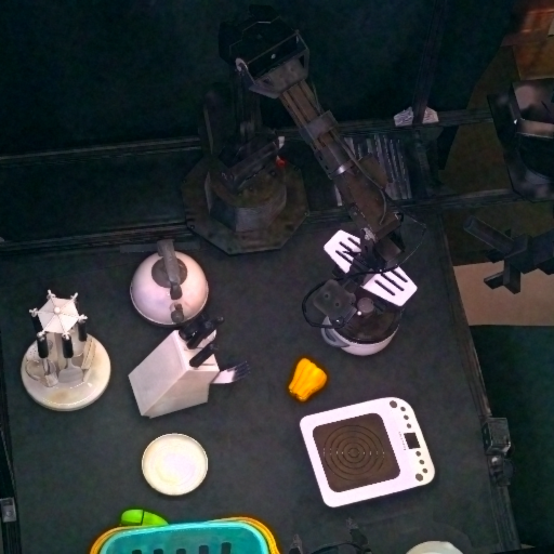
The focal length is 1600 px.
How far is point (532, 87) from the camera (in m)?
2.749
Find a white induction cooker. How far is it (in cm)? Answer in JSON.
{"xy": [358, 466], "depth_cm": 241.6}
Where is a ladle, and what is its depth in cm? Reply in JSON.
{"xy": [47, 369], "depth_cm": 239.9}
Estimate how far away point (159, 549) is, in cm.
237.1
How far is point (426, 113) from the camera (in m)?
2.734
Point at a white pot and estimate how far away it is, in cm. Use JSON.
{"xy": [359, 347], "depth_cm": 251.0}
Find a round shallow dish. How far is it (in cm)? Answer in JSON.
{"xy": [175, 460], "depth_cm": 243.8}
